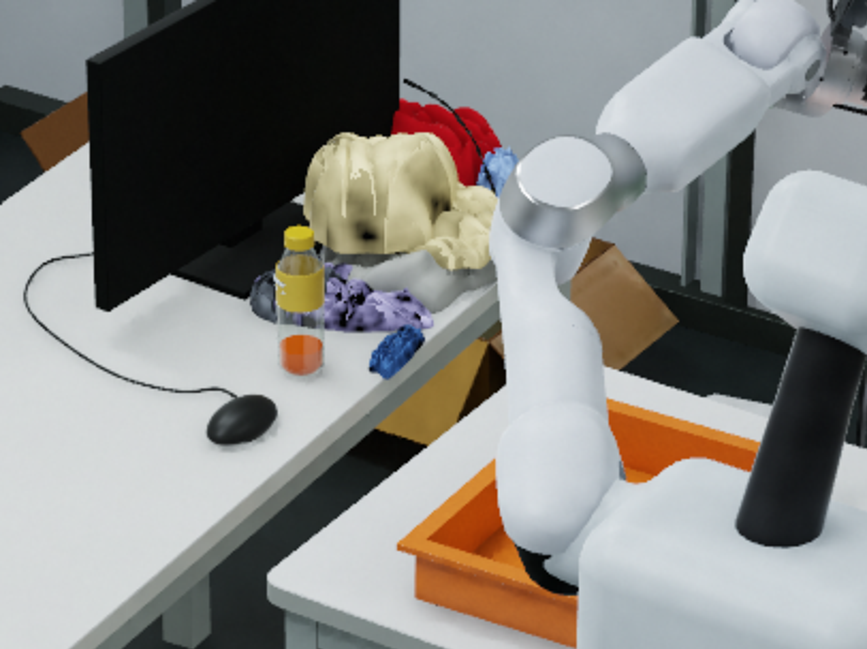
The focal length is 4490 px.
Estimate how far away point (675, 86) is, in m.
4.23
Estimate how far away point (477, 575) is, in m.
4.55
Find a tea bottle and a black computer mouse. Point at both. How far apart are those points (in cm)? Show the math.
Tea bottle: pixel (297, 351), depth ≈ 492.9 cm
Black computer mouse: pixel (221, 430), depth ≈ 480.7 cm
Gap across the image ≈ 11.4 cm
Depth gap = 492.9 − 480.7 = 12.2 cm
Straight-line distance = √(gap across the image² + depth gap²) = √(11.4² + 12.2²) = 16.7 cm
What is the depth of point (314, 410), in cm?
489.2
